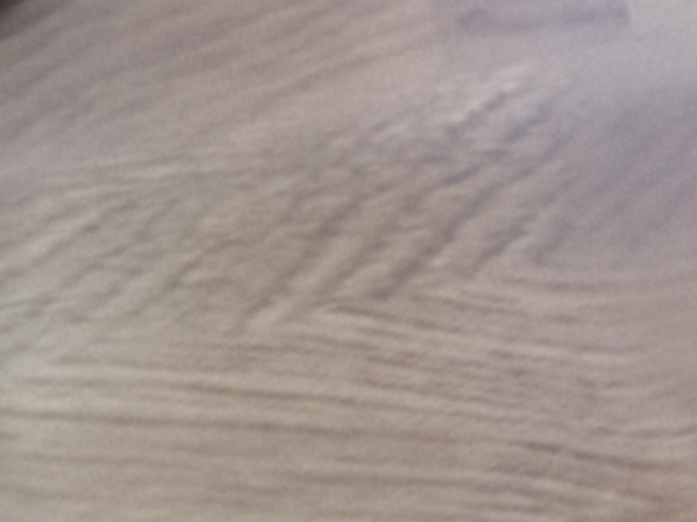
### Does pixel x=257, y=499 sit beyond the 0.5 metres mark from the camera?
no

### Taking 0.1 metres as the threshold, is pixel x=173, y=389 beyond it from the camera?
yes

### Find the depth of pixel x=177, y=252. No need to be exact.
about 0.27 metres

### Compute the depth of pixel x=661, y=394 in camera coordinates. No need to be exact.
about 0.25 metres

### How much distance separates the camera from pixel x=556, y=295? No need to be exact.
about 0.26 metres

